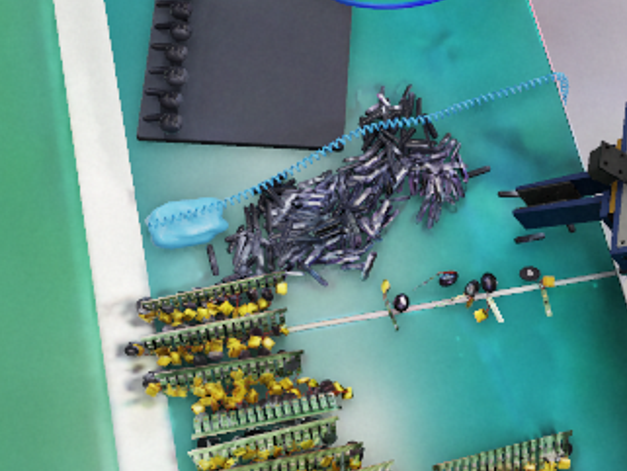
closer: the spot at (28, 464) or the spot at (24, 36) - the spot at (28, 464)
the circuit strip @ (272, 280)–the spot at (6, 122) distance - 0.30 m
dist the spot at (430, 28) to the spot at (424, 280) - 0.27 m
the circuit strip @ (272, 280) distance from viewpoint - 1.39 m
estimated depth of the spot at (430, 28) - 1.56 m
